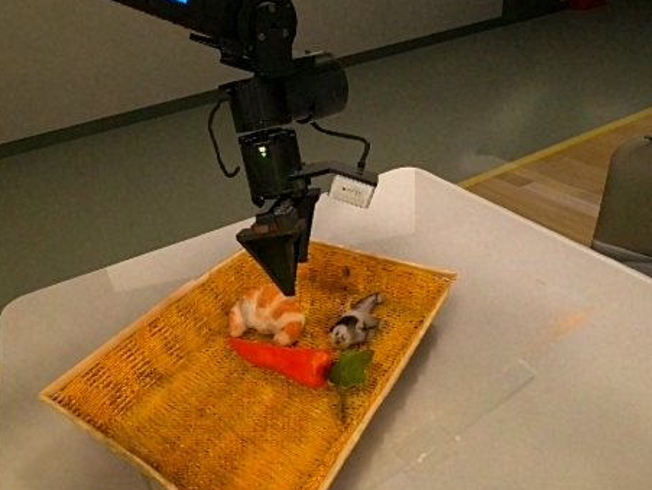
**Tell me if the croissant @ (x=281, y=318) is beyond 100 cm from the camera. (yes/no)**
No.

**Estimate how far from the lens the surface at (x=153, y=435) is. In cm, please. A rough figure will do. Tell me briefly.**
53 cm from the camera.

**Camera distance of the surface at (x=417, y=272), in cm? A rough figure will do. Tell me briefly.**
It's about 65 cm away.

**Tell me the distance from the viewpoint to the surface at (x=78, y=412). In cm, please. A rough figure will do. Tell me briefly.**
Looks like 52 cm.

